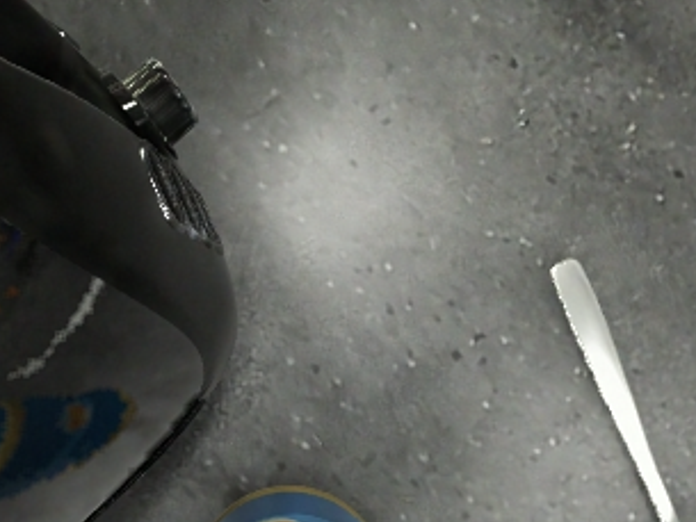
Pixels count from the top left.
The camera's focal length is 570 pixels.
Which lies at the greater depth: the point at (398, 249) or the point at (117, 295)? point at (398, 249)
How far off is the point at (379, 133) from whoever took this picture (inches)? Leave out the unit. 9.7
Tell which is farther away: the point at (133, 327) or the point at (553, 147). point at (553, 147)
By how much does the camera's distance to the point at (452, 110) exceed its distance to the point at (170, 347) (inches)? Leave out the unit. 5.0
Distance of the point at (452, 110) relative to the point at (553, 147) (inches)? Leave out the unit. 1.7
Estimate the true distance between the point at (117, 295) and the point at (398, 249). [inches] Leave out the unit. 6.1
